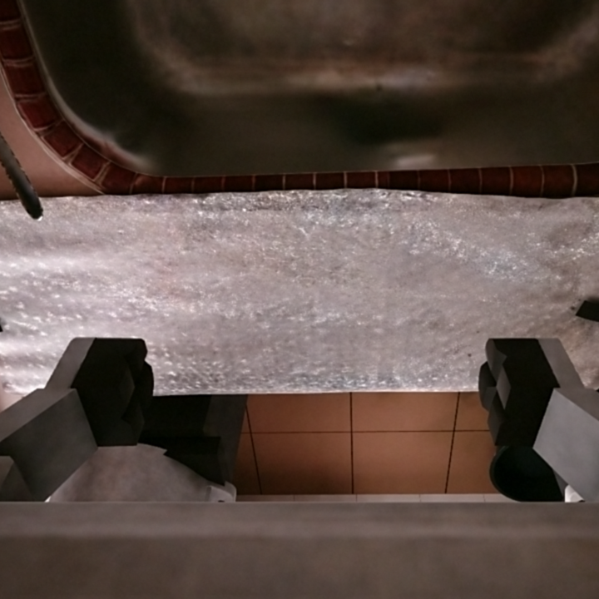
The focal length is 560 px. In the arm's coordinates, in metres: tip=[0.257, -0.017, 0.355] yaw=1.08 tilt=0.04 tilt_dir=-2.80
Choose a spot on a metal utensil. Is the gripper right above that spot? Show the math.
Metal utensil: at (21, 180)
Going straight down, the gripper lands at: (333, 30)
Offset right in the picture ≈ -0.173 m
Offset up in the picture ≈ -0.044 m
Picture right, in the arm's axes = (cos(yaw), sin(yaw)) = (cos(1.08), sin(1.08)) = (0.471, 0.882)
Picture up, in the arm's axes = (-sin(yaw), cos(yaw)) = (-0.882, 0.471)
Move = offset right · picture right + offset up · picture up = -0.173 · (0.471, 0.882) + (-0.044) · (-0.882, 0.471) = (-0.043, -0.173) m
Target = tip + move = (0.257, -0.017) + (-0.043, -0.173) = (0.214, -0.190) m
Length of the move = √((-0.043)² + (-0.173)²) = 0.178 m
Lined up (within 0.02 m)? 0.178 ≥ 0.02, so no
